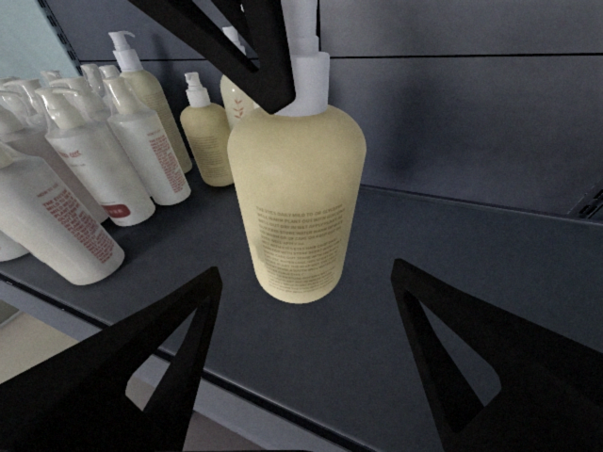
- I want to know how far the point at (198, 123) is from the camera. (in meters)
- approximately 0.323 m
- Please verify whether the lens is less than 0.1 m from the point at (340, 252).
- no
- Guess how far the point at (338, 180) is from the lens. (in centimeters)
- approximately 9.8 cm
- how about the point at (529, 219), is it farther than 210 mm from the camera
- yes
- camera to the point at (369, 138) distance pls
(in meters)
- approximately 0.345 m
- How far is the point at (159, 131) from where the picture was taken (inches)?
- approximately 12.3 in
